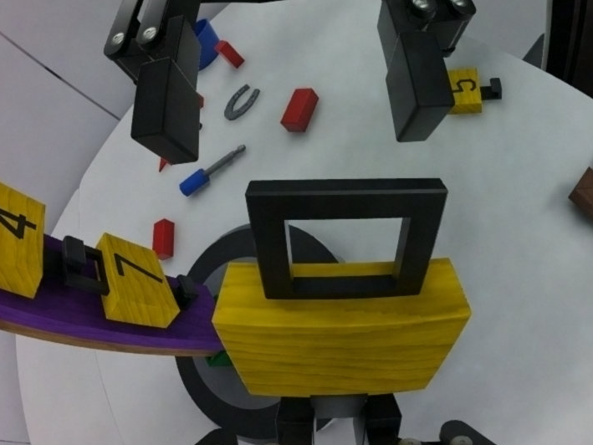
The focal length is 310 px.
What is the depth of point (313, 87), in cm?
29.5
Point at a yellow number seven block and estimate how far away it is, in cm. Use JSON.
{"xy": [130, 296], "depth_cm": 8.8}
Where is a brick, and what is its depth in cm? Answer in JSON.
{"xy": [300, 111], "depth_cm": 26.3}
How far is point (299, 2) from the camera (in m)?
0.391
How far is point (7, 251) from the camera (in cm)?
5.3
